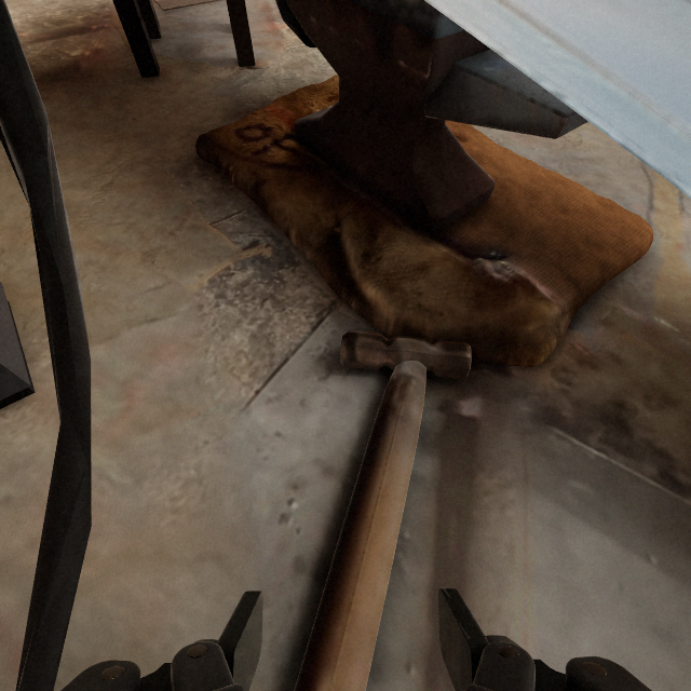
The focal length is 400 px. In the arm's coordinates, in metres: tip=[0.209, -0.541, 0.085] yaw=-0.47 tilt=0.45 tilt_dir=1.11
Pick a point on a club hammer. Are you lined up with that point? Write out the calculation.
Club hammer: pixel (347, 653)
Spot straight below the gripper: (349, 612)
Error right in the picture: about -0.002 m
Error up in the picture: about -0.019 m
Picture right, in the arm's axes = (cos(yaw), sin(yaw)) = (cos(-0.47), sin(-0.47)) = (0.892, -0.453)
Picture up, in the arm's axes = (-sin(yaw), cos(yaw)) = (0.453, 0.892)
Move = error right * picture right + error up * picture up = -0.002 * (0.892, -0.453) + (-0.019) * (0.453, 0.892) = (-0.010, -0.016) m
Target = tip + move = (0.209, -0.541) + (-0.010, -0.016) = (0.199, -0.557) m
Length of the move = sqrt((-0.010)^2 + (-0.016)^2) = 0.019 m
Lined up (within 0.02 m)? 0.019 < 0.02, so yes
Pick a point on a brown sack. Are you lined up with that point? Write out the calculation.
Brown sack: pixel (518, 289)
Spot straight below the gripper: (349, 612)
Error right in the picture: about 0.147 m
Error up in the picture: about 0.231 m
Picture right, in the arm's axes = (cos(yaw), sin(yaw)) = (cos(-0.47), sin(-0.47)) = (0.892, -0.453)
Picture up, in the arm's axes = (-sin(yaw), cos(yaw)) = (0.453, 0.892)
Move = error right * picture right + error up * picture up = 0.147 * (0.892, -0.453) + 0.231 * (0.453, 0.892) = (0.236, 0.139) m
Target = tip + move = (0.209, -0.541) + (0.236, 0.139) = (0.445, -0.402) m
Length of the move = sqrt(0.236^2 + 0.139^2) = 0.274 m
Lined up (within 0.02 m)? 0.274 >= 0.02, so no
